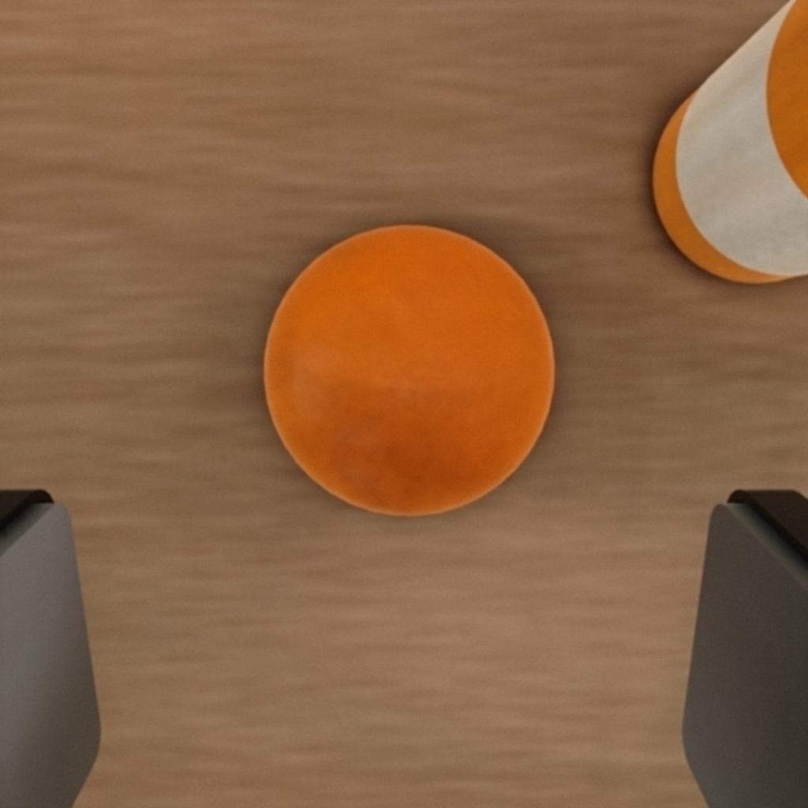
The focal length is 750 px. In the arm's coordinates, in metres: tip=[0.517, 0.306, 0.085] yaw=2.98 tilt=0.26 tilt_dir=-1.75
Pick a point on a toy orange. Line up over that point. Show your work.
Toy orange: at (382, 378)
Where the gripper would land: (396, 492)
Error right in the image ≈ -0.001 m
Error up in the image ≈ 0.024 m
Image right, in the arm's axes = (cos(yaw), sin(yaw)) = (cos(2.98), sin(2.98)) = (-0.987, 0.161)
Image up, in the arm's axes = (-sin(yaw), cos(yaw)) = (-0.161, -0.987)
Move = error right * image right + error up * image up = -0.001 * (-0.987, 0.161) + 0.024 * (-0.161, -0.987) = (-0.003, -0.024) m
Goal = tip + move = (0.517, 0.306) + (-0.003, -0.024) = (0.514, 0.282) m
Length of the move = sqrt((-0.003)^2 + (-0.024)^2) = 0.024 m
Lined up to begin with (within 0.02 m)? 0.024 >= 0.02, so no
